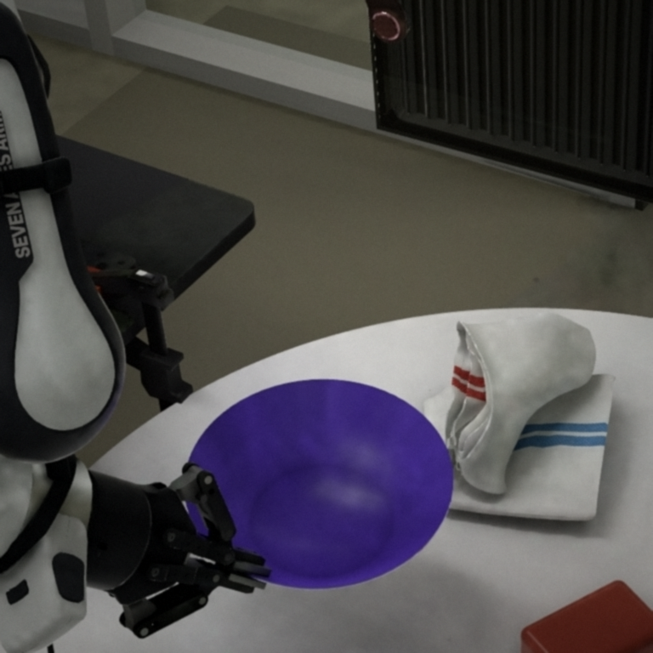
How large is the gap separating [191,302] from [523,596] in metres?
1.58

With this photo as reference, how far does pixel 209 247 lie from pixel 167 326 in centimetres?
122.3

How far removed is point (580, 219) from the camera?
2.95 meters

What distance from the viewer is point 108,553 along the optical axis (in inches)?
41.77

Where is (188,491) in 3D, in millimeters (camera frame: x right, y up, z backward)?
(-94, -112, -1122)

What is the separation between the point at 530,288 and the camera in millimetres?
2810

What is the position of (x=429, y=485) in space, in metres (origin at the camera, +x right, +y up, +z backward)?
(0.078, -0.119, -1.242)

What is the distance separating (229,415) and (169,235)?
0.37 meters

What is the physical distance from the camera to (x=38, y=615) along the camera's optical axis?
39.78 inches

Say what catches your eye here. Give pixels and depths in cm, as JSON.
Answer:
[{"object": "white towel", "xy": [469, 417], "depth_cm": 139.9}, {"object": "purple dish", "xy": [309, 511], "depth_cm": 126.7}]

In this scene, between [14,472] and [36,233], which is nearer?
[36,233]

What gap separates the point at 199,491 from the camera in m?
1.13

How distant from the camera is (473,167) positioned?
3.10 metres

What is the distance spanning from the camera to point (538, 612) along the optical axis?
132.6 cm

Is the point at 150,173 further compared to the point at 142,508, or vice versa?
the point at 150,173

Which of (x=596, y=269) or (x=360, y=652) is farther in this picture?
(x=596, y=269)

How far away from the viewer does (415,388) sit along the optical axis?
5.056 feet

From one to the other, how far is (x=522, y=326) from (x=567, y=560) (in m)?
0.20
